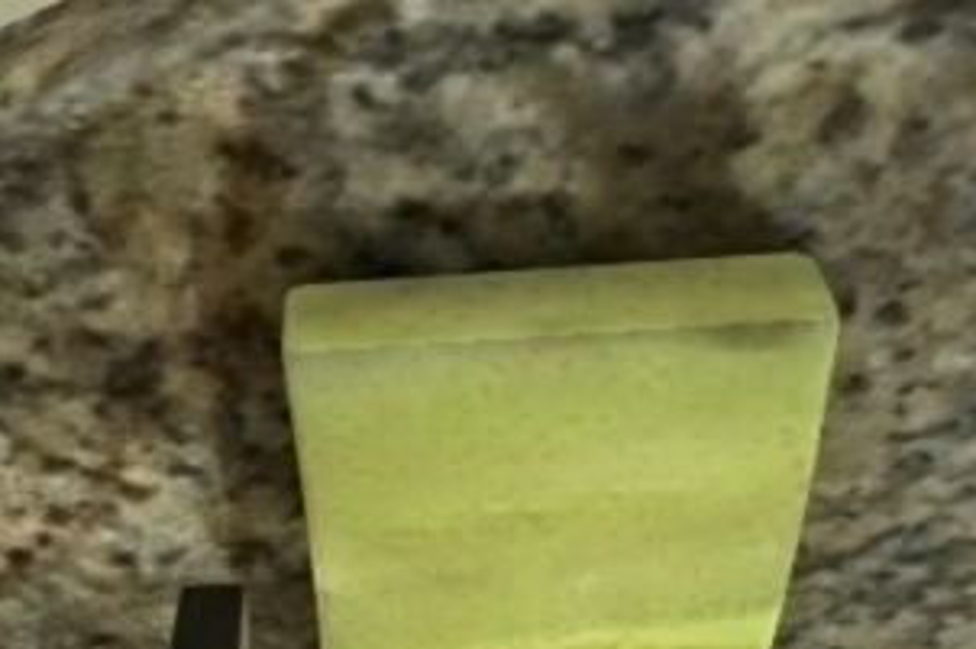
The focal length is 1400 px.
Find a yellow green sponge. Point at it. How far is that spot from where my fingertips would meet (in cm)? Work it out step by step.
Where the fingertips would meet: at (606, 601), depth ≈ 17.2 cm
Yellow green sponge: at (586, 524), depth ≈ 18.6 cm
Forward = object depth - fingertip depth = 18.6 - 17.2 = 1.4 cm
Right of the fingertips ≈ 0.0 cm
Down from the fingertips ≈ -0.8 cm
Straight-line distance = √(forward² + right² + down²) = √(1.4² + 0.0² + (-0.8)²) = 1.6 cm
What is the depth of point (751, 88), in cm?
15.8
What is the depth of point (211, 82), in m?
0.162
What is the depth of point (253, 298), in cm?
18.1
